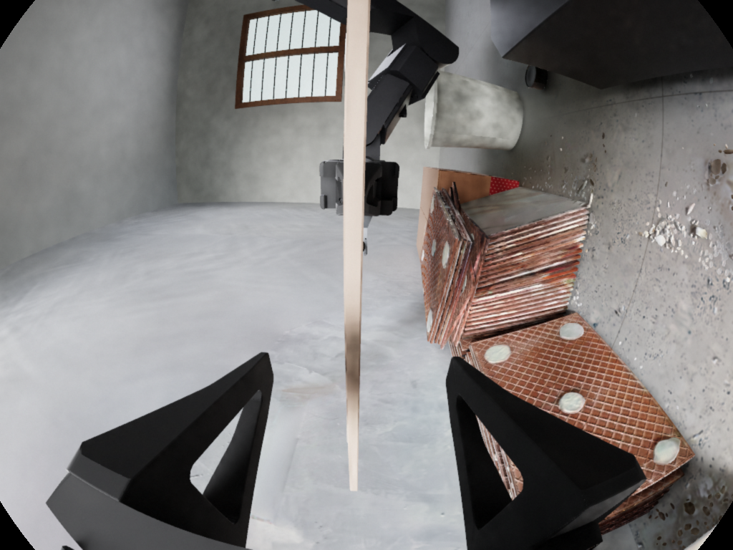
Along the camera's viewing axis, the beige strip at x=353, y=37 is 7 cm out.
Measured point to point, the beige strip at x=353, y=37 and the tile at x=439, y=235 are 62 cm apart.
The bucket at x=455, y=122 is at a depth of 82 cm.
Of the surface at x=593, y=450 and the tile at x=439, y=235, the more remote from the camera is the tile at x=439, y=235.
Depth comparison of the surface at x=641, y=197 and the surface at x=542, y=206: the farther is the surface at x=542, y=206.
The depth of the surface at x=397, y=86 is 42 cm.
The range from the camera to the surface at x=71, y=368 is 45 cm.
